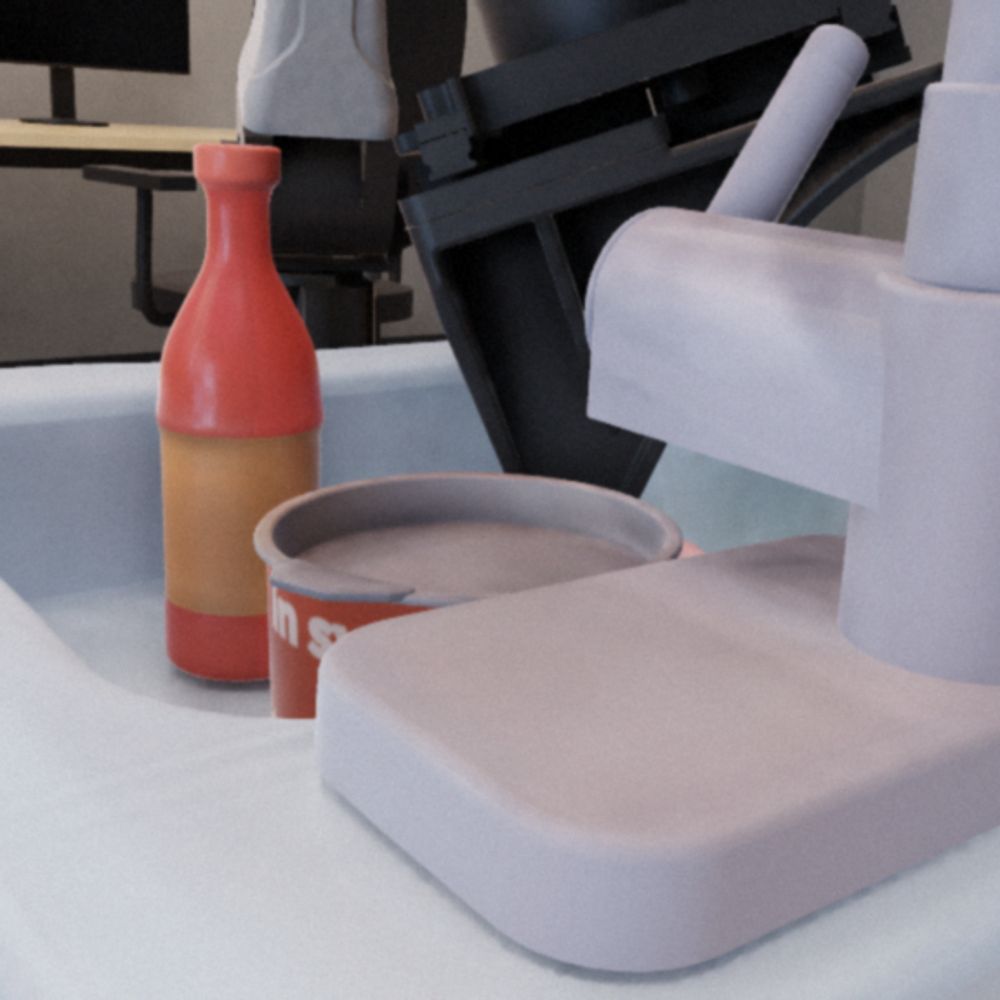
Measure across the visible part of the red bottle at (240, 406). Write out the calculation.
True size ~ 10.8 cm
Opposite edges: (240, 144), (240, 680)
Size in the image = 680 - 144 = 536 px
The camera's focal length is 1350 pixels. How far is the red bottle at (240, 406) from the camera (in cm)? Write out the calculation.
Distance = focal length * true size / size in the image = 1350 * 10.8 / 536 = 27.2 cm
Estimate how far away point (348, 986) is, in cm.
10.3
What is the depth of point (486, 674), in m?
0.13
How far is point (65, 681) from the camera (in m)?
0.15
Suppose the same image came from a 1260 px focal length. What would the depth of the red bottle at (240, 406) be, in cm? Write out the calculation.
Distance = focal length * true size / size in the image = 1260 * 10.8 / 536 = 25.4 cm
